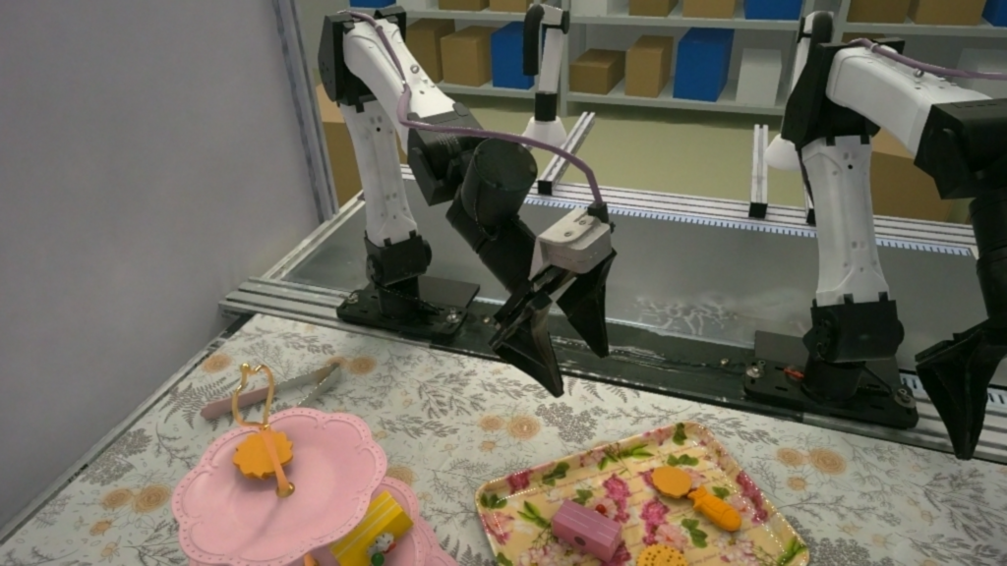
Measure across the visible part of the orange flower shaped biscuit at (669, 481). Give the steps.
Real size ≈ 4.5 cm
Endpoints: (651, 477), (692, 486)
Size in the image = √((692 - 651)² + (486 - 477)²) = 42 px
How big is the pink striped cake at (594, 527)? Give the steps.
Real size ≈ 7.0 cm
Endpoints: (558, 509), (620, 541)
Size in the image = √((620 - 558)² + (541 - 509)²) = 70 px
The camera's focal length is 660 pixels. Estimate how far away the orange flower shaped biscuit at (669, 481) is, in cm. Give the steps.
Depth = focal length × real size / size in the image = 660 × 4.5 / 42 = 70.7 cm
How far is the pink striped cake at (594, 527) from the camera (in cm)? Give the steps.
Depth = focal length × real size / size in the image = 660 × 7.0 / 70 = 66.0 cm
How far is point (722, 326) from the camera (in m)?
0.985
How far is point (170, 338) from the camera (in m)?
1.007
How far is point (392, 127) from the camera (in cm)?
85.9
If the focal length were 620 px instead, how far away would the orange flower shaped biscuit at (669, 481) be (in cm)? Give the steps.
Depth = focal length × real size / size in the image = 620 × 4.5 / 42 = 66.4 cm
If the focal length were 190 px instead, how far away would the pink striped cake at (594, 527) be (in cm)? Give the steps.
Depth = focal length × real size / size in the image = 190 × 7.0 / 70 = 19.0 cm
